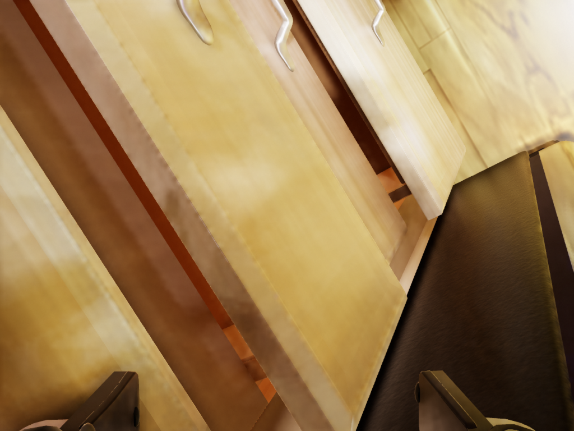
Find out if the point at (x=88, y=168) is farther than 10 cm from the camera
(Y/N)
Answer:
Y
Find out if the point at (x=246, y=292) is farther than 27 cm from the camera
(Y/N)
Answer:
N
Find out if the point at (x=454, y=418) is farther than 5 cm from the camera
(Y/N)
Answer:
Y
